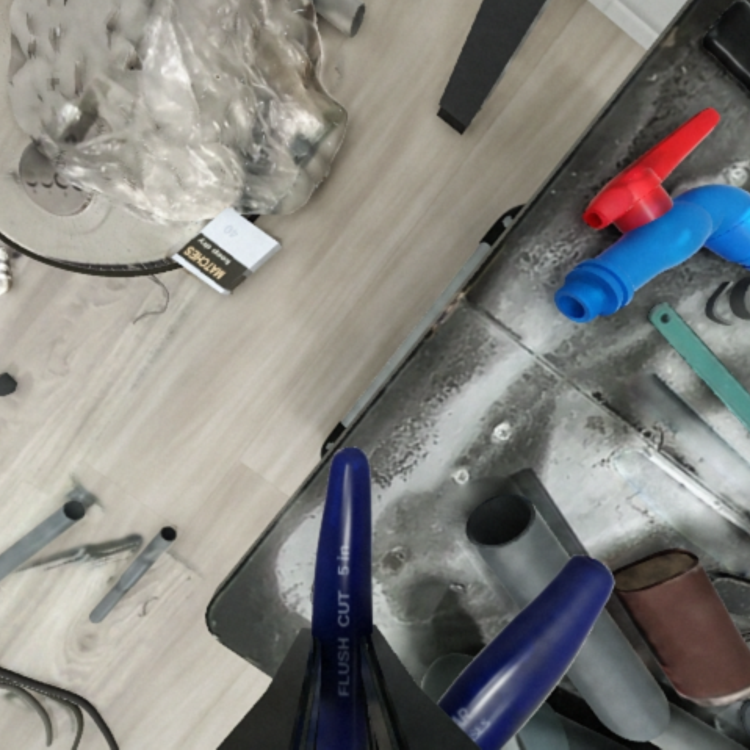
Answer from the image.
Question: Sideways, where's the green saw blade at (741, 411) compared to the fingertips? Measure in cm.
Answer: Approximately 19.9 cm right.

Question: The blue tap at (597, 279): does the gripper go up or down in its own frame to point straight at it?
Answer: In the end effector's frame, the vertical direction toward the blue tap at (597, 279) is up.

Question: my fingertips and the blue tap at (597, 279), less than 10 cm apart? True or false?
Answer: False

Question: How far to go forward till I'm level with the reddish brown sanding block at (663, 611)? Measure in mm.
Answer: Roughly 59 mm ahead of the tips.

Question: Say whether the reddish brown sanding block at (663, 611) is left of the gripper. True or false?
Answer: False

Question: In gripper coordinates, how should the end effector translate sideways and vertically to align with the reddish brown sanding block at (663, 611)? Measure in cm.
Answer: It's 16.0 cm right and 3.3 cm down in the gripper's frame.

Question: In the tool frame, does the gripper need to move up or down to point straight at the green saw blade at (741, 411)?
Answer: Shift up.

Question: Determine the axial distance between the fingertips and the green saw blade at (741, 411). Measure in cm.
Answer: Approx. 6.3 cm.

